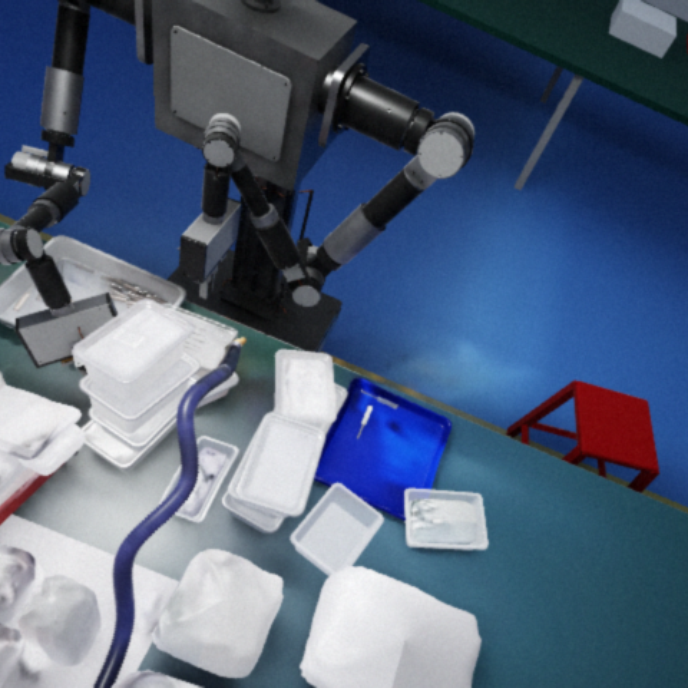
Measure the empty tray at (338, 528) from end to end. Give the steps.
True size ≈ 14.4 cm
Endpoints: (311, 563), (360, 500)
Size in pixels = √((360 − 311)² + (563 − 500)²) = 80 px
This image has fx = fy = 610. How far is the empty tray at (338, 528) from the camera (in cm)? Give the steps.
Depth = focal length × true size ÷ size in pixels = 610 × 14.4 ÷ 80 = 109.8 cm
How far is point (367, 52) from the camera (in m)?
1.121
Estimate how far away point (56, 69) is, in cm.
118.3
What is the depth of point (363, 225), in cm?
116.2
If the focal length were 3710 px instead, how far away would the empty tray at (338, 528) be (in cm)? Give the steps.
Depth = focal length × true size ÷ size in pixels = 3710 × 14.4 ÷ 80 = 667.8 cm
